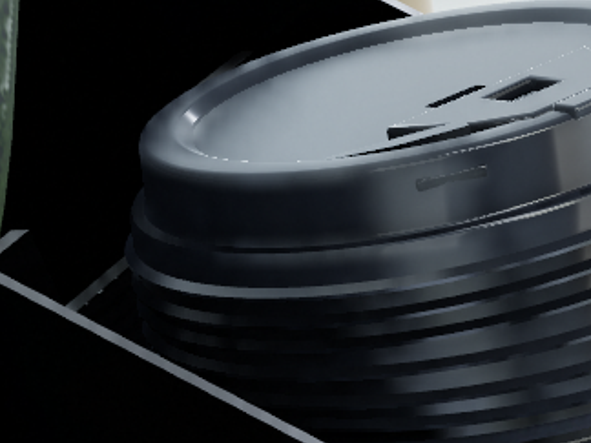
Find the depth of the black lid seen at x=301, y=143.
A) 30.9 cm
B) 17.6 cm
C) 54.3 cm
=> C
Could you tell me how far apart the black lid seen at x=301, y=143 and the surface at x=573, y=177 really are?
A) 1.3 cm
B) 1.9 cm
C) 2.8 cm
D) 4.2 cm
=> D
What depth does the camera see the surface at x=526, y=92 at?
A) 7.1 cm
B) 14.0 cm
C) 27.5 cm
D) 54.3 cm
=> D
Relative to the surface at x=573, y=177, how far back does the surface at x=274, y=10 sit?
A) 10.3 cm
B) 6.2 cm
=> A
